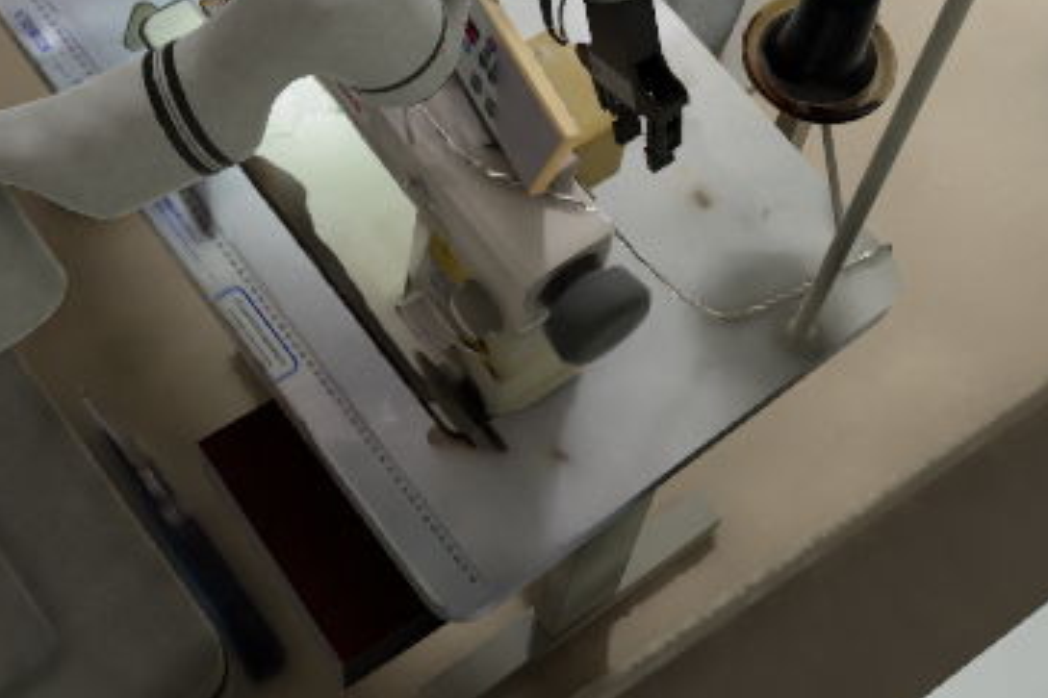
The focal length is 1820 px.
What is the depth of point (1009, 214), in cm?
258.0
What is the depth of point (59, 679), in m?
1.779
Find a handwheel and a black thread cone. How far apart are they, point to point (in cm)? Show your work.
Handwheel: pixel (599, 292), depth ≈ 126.8 cm
Black thread cone: pixel (832, 41), depth ≈ 137.6 cm
Difference in the image plane ≈ 25.3 cm
Depth difference = 137.6 - 126.8 = 10.8 cm
Total distance = √(difference in the image plane² + depth difference²) = √(25.3² + 10.8²) = 27.5 cm
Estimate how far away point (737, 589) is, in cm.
217.4
